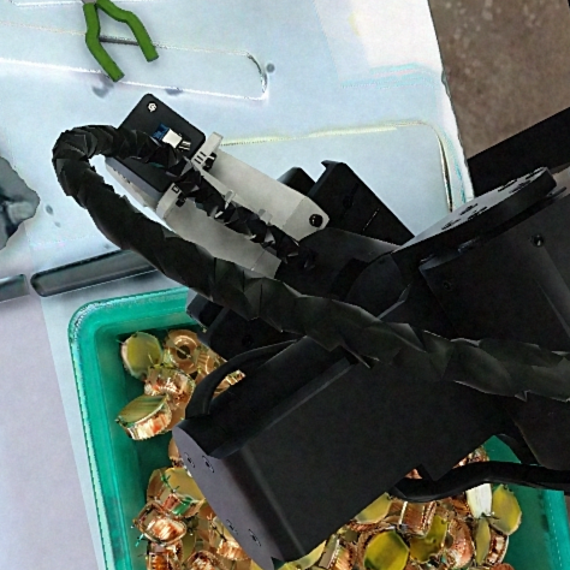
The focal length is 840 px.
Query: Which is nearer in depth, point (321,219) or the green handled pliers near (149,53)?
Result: Point (321,219)
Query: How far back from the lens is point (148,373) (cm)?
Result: About 55.9 centimetres
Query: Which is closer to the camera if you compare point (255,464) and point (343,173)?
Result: Point (255,464)
